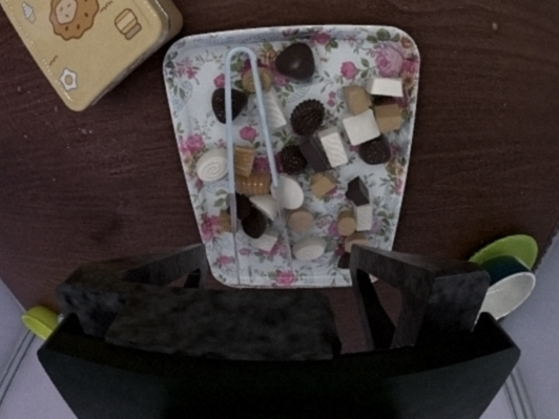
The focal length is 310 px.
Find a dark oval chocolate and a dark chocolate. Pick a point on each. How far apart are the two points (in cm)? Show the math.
Dark oval chocolate: pixel (313, 117), depth ≈ 25.4 cm
Dark chocolate: pixel (381, 149), depth ≈ 26.6 cm
Gap across the image ≈ 6.8 cm
Depth gap = 26.6 - 25.4 = 1.2 cm
Straight-line distance = √(gap across the image² + depth gap²) = √(6.8² + 1.2²) = 6.9 cm
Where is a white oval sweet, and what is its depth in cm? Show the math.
Pixel: (303, 252)
Opposite edges: (292, 248), (325, 248)
Size in the image = 325 - 292 = 33 px
True size ≈ 3.8 cm
Depth = focal length · true size / size in the image = 310 · 3.8 / 33 = 35.7 cm
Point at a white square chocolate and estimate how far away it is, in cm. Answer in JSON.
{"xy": [364, 131], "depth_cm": 26.3}
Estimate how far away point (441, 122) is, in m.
0.271
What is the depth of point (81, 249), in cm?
39.5
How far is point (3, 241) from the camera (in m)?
0.416
